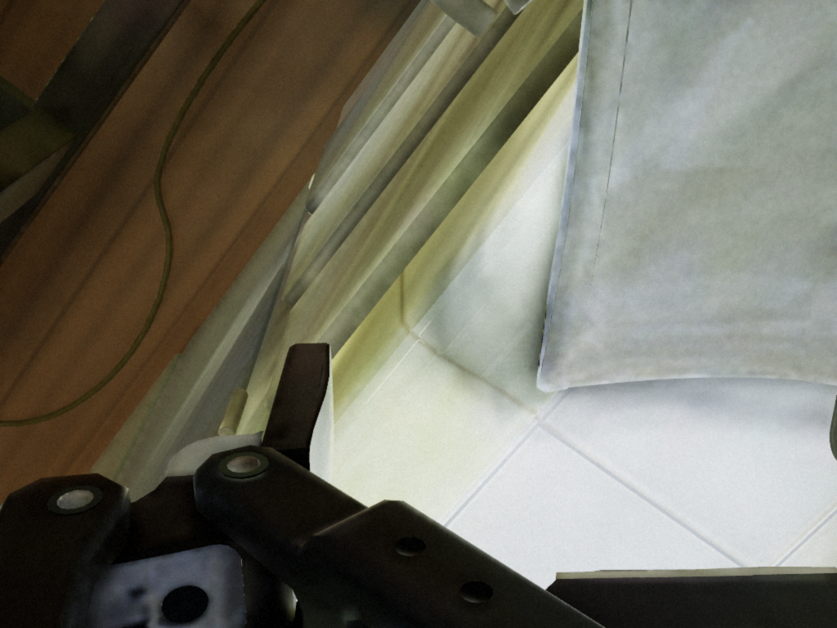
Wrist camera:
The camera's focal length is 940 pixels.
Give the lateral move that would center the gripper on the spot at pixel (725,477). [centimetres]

right: 8.1

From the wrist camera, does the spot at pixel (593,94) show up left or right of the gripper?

right

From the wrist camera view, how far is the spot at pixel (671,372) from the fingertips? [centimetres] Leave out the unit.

13.9

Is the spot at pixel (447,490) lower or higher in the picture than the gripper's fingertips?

lower

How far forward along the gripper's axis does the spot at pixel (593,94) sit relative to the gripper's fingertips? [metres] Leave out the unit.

0.099

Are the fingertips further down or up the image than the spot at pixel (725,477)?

up

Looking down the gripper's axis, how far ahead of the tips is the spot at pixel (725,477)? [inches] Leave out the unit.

4.9

